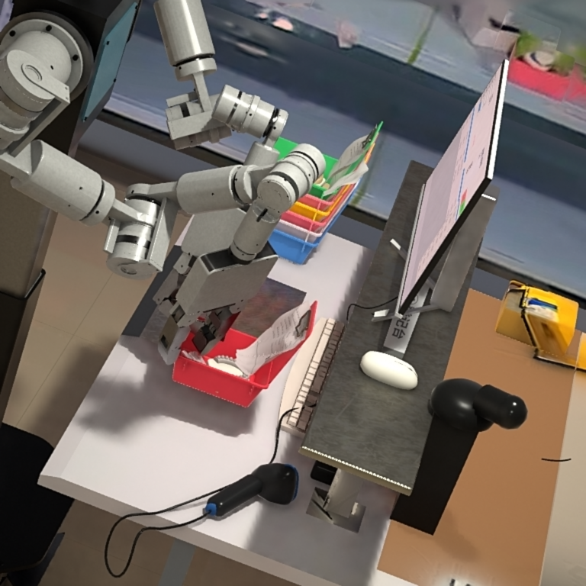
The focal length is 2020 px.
What's the z-distance of the black handheld barcode scanner seen at x=283, y=490 from the camera?
3.57 metres.

Need depth of the computer monitor seen at x=469, y=172 from the camera.
3.65 metres.

Does the green plastic bin seen at x=352, y=154 appear closer to the camera than the surface at x=149, y=195 in this picture? (Y/N)
N.

I want to know how far the black stand seen at x=481, y=410 is from the camera.
3.50 metres.

